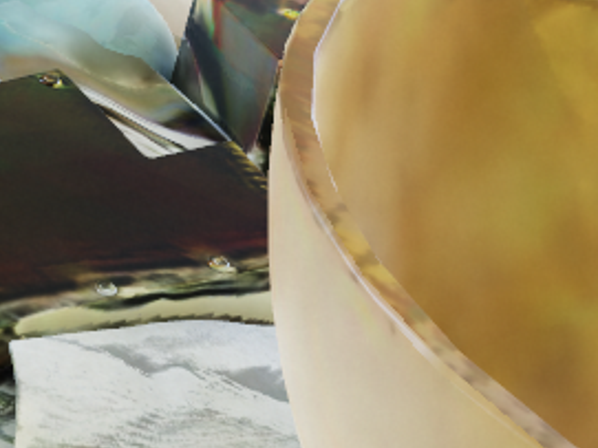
the depth at the point at x=146, y=144?
Answer:
~64.4 centimetres
Which is farther away in this picture, the point at x=396, y=296 or the point at x=51, y=318?
Answer:
The point at x=51, y=318
The point at x=87, y=230 or the point at x=351, y=318: which one is nearer the camera?
Answer:
The point at x=351, y=318
What's the distance to the point at x=321, y=435 from the camera position?
Answer:
~42.9 centimetres
